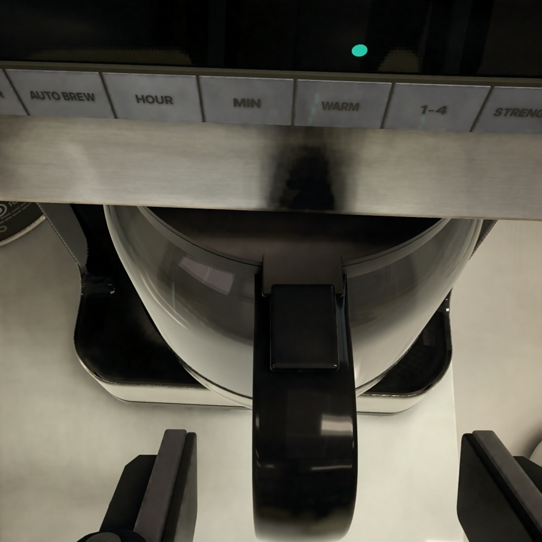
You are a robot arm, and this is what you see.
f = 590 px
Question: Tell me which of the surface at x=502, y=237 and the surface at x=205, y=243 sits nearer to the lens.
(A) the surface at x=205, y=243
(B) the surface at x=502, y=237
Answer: A

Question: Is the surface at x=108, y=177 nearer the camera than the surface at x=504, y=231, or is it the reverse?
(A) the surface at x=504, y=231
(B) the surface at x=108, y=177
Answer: B

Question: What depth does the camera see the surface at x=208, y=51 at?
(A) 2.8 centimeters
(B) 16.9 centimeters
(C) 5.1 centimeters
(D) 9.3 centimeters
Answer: D

